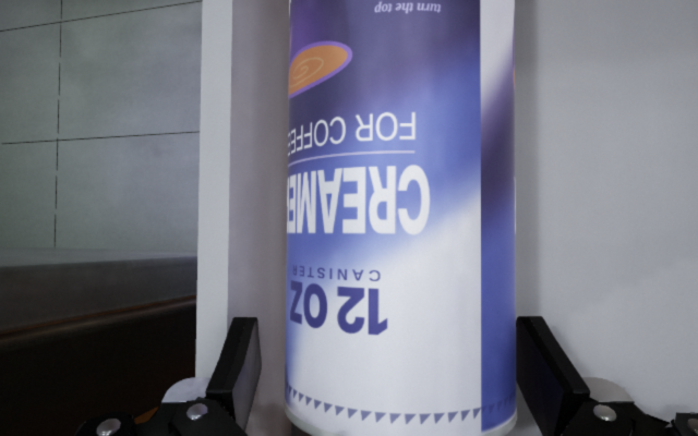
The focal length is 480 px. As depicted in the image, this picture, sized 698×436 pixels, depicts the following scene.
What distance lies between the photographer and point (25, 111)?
4.055 ft

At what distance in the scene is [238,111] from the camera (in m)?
0.171

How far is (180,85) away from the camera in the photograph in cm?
110.5

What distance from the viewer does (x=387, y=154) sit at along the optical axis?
12.9 cm

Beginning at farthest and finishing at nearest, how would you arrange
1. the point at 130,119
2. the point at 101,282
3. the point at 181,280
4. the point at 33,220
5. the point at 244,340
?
the point at 33,220
the point at 130,119
the point at 181,280
the point at 101,282
the point at 244,340

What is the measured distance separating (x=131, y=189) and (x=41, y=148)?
29.6cm

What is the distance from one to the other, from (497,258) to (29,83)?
1.441 meters

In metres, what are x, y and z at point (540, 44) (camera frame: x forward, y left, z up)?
(0.191, -0.076, 0.069)

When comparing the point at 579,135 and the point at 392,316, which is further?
the point at 579,135

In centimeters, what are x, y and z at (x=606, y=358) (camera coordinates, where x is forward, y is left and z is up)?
(18.1, -9.7, -5.3)

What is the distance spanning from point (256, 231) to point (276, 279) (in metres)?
0.027

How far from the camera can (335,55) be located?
0.446 feet

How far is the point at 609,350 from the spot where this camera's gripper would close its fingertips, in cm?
8.6

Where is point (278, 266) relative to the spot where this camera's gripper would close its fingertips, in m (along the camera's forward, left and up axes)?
(0.027, 0.042, 0.015)

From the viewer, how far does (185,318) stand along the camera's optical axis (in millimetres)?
730

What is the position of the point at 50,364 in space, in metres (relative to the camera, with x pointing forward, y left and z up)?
(0.506, 0.314, -0.154)

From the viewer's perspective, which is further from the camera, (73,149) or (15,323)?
(73,149)

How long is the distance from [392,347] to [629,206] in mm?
115

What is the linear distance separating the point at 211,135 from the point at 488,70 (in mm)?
94

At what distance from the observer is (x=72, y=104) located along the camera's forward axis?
1193mm

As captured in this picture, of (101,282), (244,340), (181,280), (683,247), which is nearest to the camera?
(244,340)

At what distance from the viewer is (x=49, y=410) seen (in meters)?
0.505

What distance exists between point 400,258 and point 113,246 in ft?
3.826

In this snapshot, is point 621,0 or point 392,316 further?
point 621,0

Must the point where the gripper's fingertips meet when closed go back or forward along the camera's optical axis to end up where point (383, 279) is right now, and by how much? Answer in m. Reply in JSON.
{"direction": "back", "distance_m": 0.048}

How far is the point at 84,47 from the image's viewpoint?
3.899 feet

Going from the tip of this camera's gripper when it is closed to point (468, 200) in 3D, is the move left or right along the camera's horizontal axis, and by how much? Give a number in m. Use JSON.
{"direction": "right", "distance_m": 0.020}
